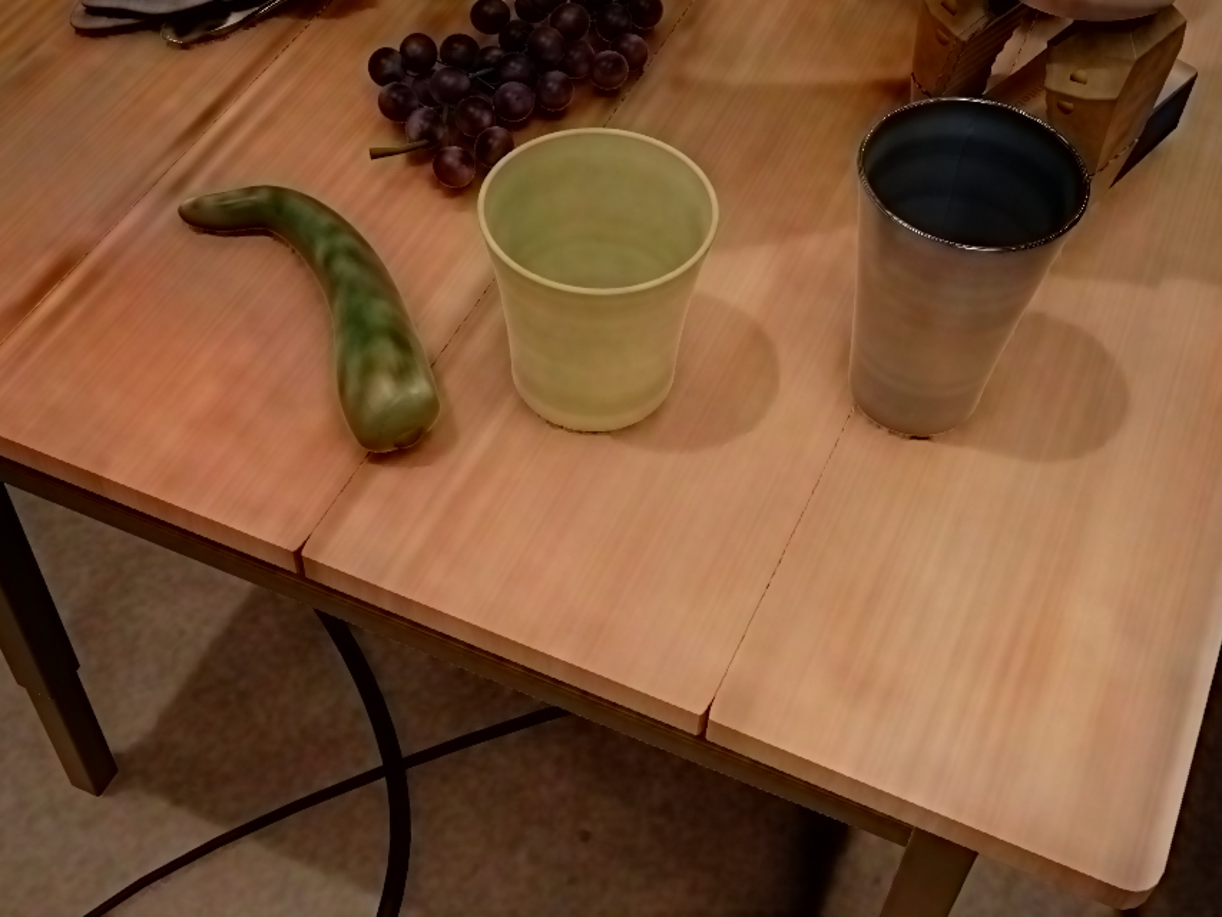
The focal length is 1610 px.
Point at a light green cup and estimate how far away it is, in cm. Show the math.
Pixel: (582, 356)
Opposite edges: (579, 129), (644, 418)
Size in pixels = sqrt((644 - 579)^2 + (418 - 129)^2) = 296 px
Physical size: about 10.4 cm
Depth = focal length * physical size / size in pixels = 1610 * 10.4 / 296 = 56.6 cm
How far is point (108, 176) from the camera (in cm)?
65.5
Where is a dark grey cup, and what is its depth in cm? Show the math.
Pixel: (1014, 199)
Opposite edges: (851, 393), (1012, 106)
Size in pixels = sqrt((1012 - 851)^2 + (393 - 106)^2) = 329 px
Physical size: about 11.5 cm
Depth = focal length * physical size / size in pixels = 1610 * 11.5 / 329 = 56.3 cm
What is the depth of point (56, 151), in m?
0.66
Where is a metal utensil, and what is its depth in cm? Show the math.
Pixel: (201, 25)
Opposite edges: (161, 36), (274, 8)
Size in pixels = sqrt((274 - 161)^2 + (36 - 8)^2) = 116 px
Physical size: about 5.1 cm
Depth = focal length * physical size / size in pixels = 1610 * 5.1 / 116 = 70.8 cm
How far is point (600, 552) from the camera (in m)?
0.55
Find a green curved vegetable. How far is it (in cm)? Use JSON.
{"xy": [377, 347], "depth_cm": 55.6}
